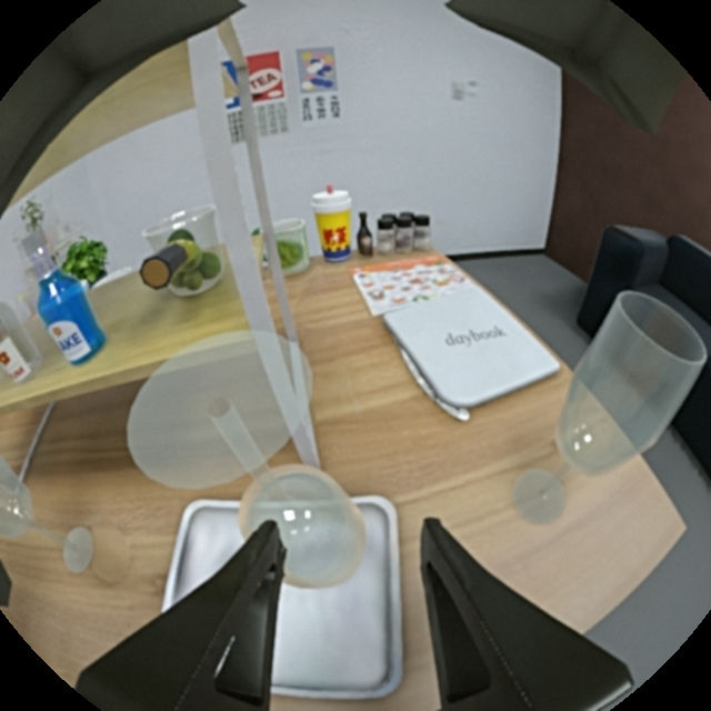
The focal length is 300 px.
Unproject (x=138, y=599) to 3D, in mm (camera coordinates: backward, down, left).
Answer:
(-162, 229, 204)

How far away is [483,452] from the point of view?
0.903 feet

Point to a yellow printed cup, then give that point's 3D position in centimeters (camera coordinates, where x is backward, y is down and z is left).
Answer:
(337, 238), at (-59.2, -24.3, 3.8)

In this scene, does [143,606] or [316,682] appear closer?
[316,682]

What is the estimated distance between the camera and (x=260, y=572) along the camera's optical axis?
61 millimetres

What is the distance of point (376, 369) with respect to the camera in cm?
37.9

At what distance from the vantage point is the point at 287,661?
13.7 cm

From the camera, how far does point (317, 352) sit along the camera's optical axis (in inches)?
16.23

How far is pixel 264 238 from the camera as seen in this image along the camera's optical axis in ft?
1.055

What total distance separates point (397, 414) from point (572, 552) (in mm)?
236

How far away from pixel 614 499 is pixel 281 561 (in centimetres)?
32.7

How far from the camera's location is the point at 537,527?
0.678 ft

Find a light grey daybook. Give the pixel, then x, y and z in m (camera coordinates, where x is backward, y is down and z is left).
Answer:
[486,352], at (-0.366, -0.004, -0.169)

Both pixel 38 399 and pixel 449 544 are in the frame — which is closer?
pixel 449 544

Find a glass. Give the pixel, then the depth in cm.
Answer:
(591,437), 13.0 cm

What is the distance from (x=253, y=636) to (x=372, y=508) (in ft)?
0.639

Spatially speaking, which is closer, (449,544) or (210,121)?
(449,544)

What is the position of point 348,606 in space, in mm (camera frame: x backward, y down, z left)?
(-174, 191, 6)

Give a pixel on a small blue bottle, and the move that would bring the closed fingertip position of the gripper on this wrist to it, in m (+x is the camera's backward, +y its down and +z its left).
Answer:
[70, 308], offset (-0.050, -0.090, 0.191)

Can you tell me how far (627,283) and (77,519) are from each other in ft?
6.818

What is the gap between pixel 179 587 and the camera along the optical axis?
176 millimetres
